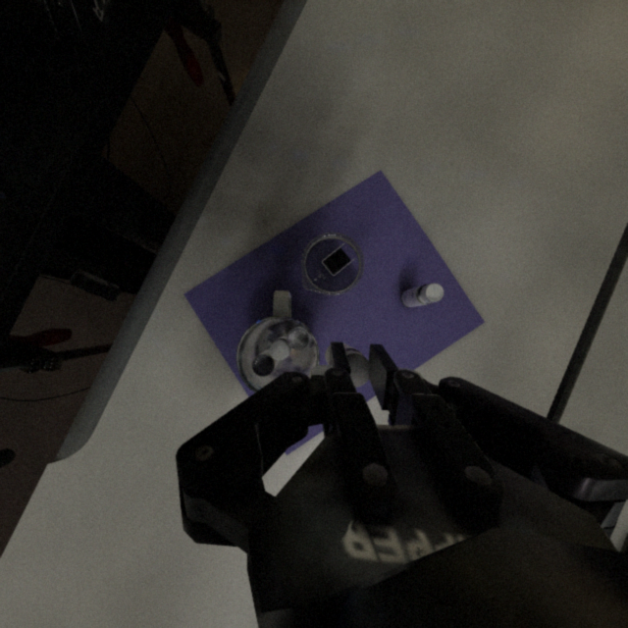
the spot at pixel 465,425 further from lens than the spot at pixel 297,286 no
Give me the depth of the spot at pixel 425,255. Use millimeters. 384
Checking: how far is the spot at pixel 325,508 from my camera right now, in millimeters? 64
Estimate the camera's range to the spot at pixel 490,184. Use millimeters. 393
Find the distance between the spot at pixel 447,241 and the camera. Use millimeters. 389
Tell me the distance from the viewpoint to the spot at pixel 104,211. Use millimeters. 401
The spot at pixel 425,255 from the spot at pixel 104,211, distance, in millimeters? 472
